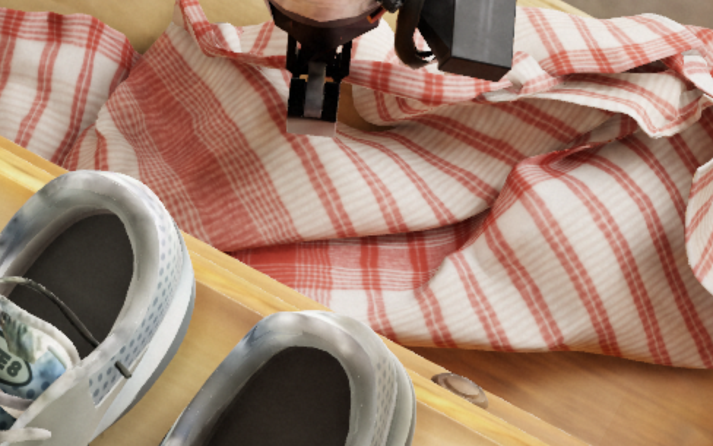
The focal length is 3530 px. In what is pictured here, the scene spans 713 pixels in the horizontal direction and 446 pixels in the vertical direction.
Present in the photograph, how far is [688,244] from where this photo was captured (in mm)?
1903

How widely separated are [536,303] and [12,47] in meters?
0.326

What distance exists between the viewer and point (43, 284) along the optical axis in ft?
5.014

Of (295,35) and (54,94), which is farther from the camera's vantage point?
(54,94)

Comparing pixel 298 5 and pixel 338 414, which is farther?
pixel 298 5

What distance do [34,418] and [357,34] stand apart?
0.469 metres

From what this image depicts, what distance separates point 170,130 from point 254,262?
89 millimetres

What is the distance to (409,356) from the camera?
1.610 m

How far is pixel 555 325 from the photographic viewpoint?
1.942 m

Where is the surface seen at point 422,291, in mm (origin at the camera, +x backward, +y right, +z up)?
(-1935, 36, -38)

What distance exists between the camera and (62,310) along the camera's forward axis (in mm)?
1467

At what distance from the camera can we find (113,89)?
6.576 ft

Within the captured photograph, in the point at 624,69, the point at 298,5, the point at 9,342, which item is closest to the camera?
the point at 9,342

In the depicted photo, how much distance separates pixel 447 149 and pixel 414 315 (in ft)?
0.402

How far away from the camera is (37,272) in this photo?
152.9cm

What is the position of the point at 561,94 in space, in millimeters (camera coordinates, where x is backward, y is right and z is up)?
(-1933, 112, 70)

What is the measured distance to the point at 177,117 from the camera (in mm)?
1972

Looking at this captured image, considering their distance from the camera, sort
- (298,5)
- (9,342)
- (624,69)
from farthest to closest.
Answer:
(624,69), (298,5), (9,342)

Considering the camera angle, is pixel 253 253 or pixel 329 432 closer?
pixel 329 432

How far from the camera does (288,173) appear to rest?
195.0 centimetres

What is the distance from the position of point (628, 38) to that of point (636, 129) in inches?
2.15

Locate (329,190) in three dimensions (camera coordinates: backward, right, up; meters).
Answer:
(-1.951, -0.015, 0.018)

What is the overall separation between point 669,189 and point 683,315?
0.071 m
